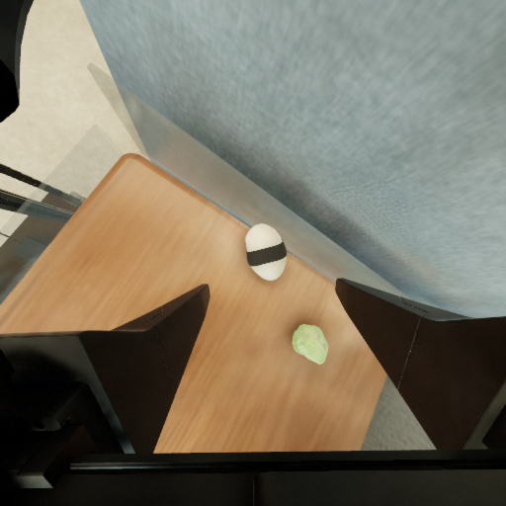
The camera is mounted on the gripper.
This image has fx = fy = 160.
How far is the white toy sushi in front of your fingers, counting only the gripper's forward direction?
A. 2.0 centimetres B. 3.1 centimetres
B
How much more forward travel do the fingers need to be level with pixel [299, 316]?
A. 3.2 centimetres B. 9.8 centimetres C. 5.6 centimetres D. 1.8 centimetres
C
how much do we translate the arm in the plane perpendicular to the gripper's axis to target pixel [299, 316]
A. left by 4.0 centimetres; up by 7.0 centimetres B. right by 4.0 centimetres; down by 7.0 centimetres C. right by 4.0 centimetres; up by 7.0 centimetres D. left by 4.0 centimetres; down by 7.0 centimetres
B
Give the end-effector-frame move to pixel [413, 49], all three parts.
A. left by 6.4 centimetres; up by 12.7 centimetres; forward by 0.7 centimetres B. right by 6.4 centimetres; up by 12.7 centimetres; forward by 0.7 centimetres C. left by 6.4 centimetres; down by 12.7 centimetres; forward by 0.7 centimetres D. right by 6.4 centimetres; down by 12.7 centimetres; forward by 0.7 centimetres
B
Using the camera on the wrist, should the hand be nudged up or down to point right at the white toy sushi?
A. down B. up
B
Work out how much the end effector should move sideways and vertically to point at pixel [243, 70].
A. right by 2.0 centimetres; down by 14.2 centimetres B. left by 2.0 centimetres; up by 14.2 centimetres C. right by 2.0 centimetres; up by 14.2 centimetres D. left by 2.0 centimetres; down by 14.2 centimetres
B
How far must you still advance to be level with pixel [243, 70]?
A. 2.5 centimetres B. 7.7 centimetres C. 4.4 centimetres D. 1.4 centimetres
C
Please report the left/right offset of the white toy sushi from the gripper.
Left by 0.6 centimetres.
